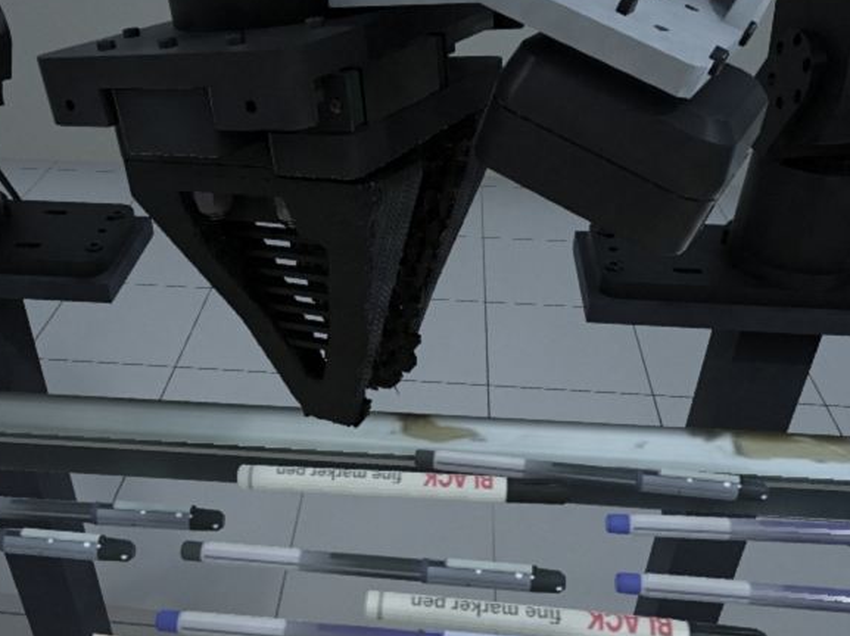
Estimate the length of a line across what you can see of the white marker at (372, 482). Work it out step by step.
Real span ≈ 10.7 cm
Edges: (237, 476), (505, 489)
Span in pixels = √((505 − 237)² + (489 − 476)²) = 268 px
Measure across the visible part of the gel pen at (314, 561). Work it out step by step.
Real span ≈ 8.8 cm
Edges: (181, 550), (421, 570)
Span in pixels = √((421 − 181)² + (570 − 550)²) = 241 px
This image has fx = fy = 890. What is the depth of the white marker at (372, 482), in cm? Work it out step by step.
Distance = focal length × real span ÷ span in pixels = 890 × 10.7 ÷ 268 = 35.5 cm
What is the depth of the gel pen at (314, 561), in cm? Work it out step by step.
Distance = focal length × real span ÷ span in pixels = 890 × 8.8 ÷ 241 = 32.5 cm
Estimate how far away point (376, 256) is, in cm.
18.5
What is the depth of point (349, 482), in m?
0.356
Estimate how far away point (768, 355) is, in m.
0.481
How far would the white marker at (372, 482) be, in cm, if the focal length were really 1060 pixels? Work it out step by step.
Distance = focal length × real span ÷ span in pixels = 1060 × 10.7 ÷ 268 = 42.3 cm
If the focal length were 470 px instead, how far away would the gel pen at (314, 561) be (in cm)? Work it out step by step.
Distance = focal length × real span ÷ span in pixels = 470 × 8.8 ÷ 241 = 17.2 cm
